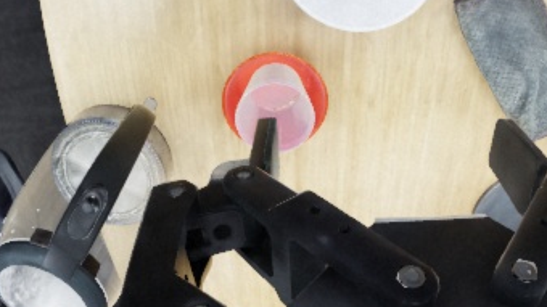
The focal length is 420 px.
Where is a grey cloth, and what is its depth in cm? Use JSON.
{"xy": [502, 49], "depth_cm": 43.6}
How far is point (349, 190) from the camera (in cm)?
55.7
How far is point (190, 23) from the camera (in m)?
0.41
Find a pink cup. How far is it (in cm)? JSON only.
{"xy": [263, 100], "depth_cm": 45.9}
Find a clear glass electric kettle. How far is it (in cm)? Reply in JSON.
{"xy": [89, 229], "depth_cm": 27.5}
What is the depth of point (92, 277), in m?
0.30
